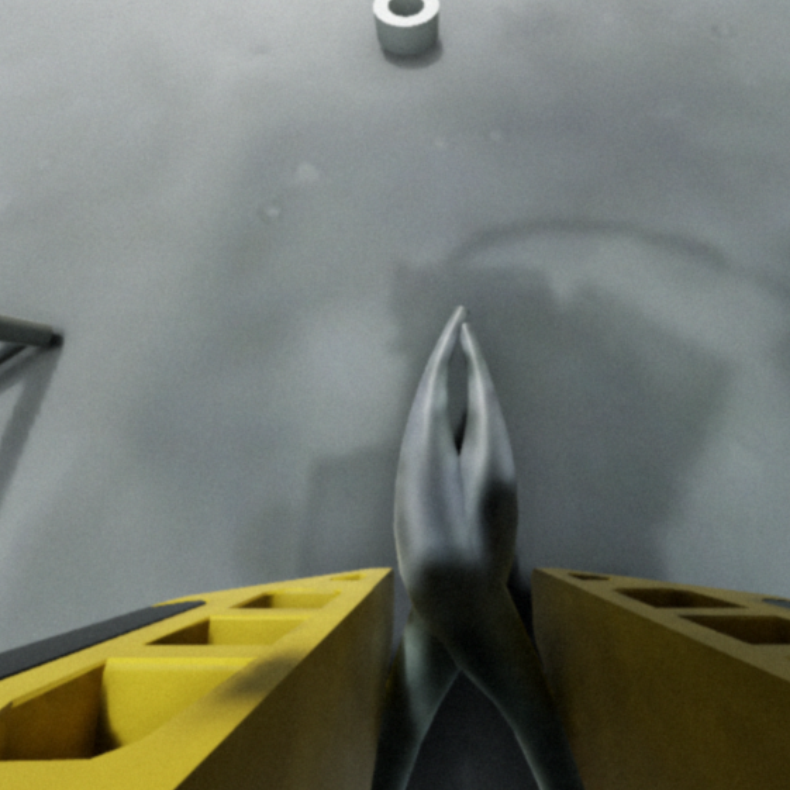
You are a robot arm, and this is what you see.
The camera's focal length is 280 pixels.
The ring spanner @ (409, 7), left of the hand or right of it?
left
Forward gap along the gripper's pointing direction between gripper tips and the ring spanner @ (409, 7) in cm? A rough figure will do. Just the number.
5
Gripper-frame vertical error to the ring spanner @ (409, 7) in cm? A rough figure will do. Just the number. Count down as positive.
-24
